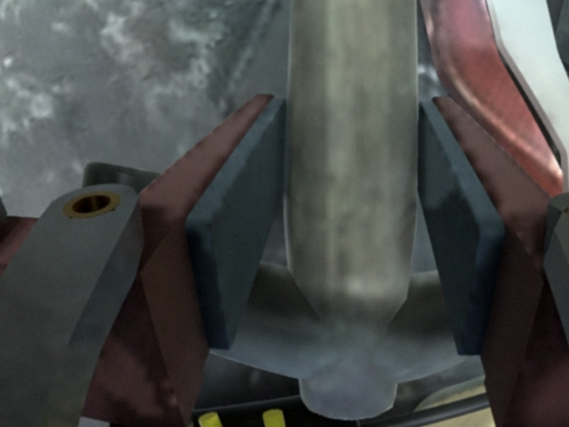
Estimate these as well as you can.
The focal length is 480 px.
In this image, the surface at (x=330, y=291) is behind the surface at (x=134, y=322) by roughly 5 cm.
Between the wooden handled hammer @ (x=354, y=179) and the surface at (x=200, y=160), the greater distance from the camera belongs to the wooden handled hammer @ (x=354, y=179).
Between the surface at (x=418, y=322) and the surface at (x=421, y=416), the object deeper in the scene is the surface at (x=421, y=416).
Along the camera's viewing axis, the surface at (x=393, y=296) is 10 cm out.
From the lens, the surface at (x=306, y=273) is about 10 cm away.
